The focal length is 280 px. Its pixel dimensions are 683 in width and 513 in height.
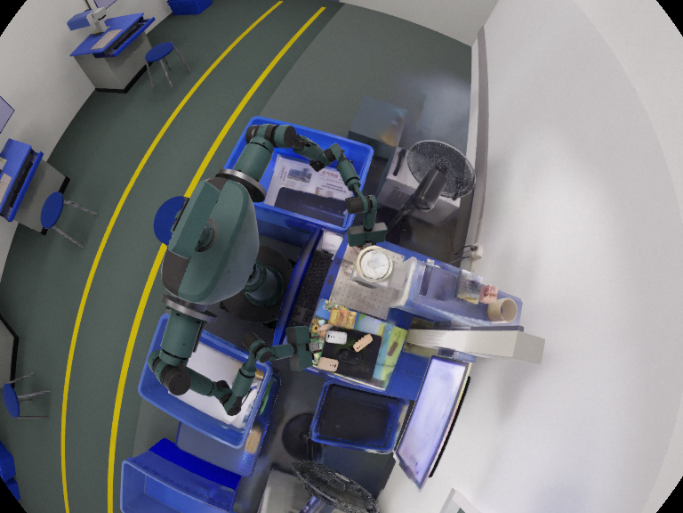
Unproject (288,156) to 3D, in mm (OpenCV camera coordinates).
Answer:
(-345, -653, 1725)

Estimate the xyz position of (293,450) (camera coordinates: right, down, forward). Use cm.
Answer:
(-34.1, 136.0, 162.2)

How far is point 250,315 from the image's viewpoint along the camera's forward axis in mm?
1577

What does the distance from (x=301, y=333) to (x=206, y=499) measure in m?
1.319

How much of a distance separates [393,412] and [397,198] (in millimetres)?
1395

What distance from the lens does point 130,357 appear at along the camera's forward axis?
1.624 m

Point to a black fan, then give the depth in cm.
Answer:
(423,158), 126.2 cm

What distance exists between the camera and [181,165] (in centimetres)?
202.1

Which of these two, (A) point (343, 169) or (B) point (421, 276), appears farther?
(A) point (343, 169)

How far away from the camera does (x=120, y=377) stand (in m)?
1.571

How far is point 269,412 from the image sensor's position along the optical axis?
52.65 inches

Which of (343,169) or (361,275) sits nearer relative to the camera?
(361,275)

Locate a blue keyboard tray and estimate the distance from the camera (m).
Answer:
(292, 295), 1.266 m

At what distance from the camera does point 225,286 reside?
0.695 metres

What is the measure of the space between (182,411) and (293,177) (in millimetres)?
1492

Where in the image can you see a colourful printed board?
(387,356)

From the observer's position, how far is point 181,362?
2.033 ft

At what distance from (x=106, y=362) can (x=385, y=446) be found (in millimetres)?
2158

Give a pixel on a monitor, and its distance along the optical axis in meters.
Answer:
(427, 437), 0.729 meters

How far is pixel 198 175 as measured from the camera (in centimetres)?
201.6

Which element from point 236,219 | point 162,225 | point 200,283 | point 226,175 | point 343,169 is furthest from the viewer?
point 162,225
